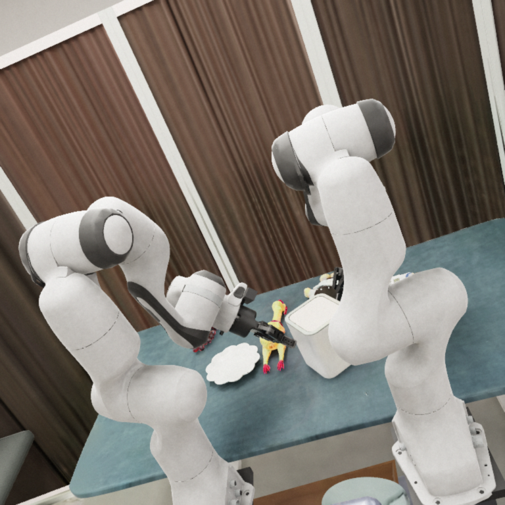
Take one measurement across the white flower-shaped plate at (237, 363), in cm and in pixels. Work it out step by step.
Actual size ≈ 17.5 cm
Edges: (207, 380), (257, 347)
Apparent size = √((257 - 207)² + (380 - 347)²) = 60 px
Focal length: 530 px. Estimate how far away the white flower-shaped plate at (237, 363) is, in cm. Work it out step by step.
Depth = focal length · actual size / apparent size = 530 · 17.5 / 60 = 154.6 cm
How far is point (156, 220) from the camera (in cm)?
189.0
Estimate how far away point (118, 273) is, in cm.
197.8
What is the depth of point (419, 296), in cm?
89.9
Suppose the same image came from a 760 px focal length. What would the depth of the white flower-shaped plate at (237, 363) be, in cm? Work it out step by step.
Depth = focal length · actual size / apparent size = 760 · 17.5 / 60 = 221.7 cm
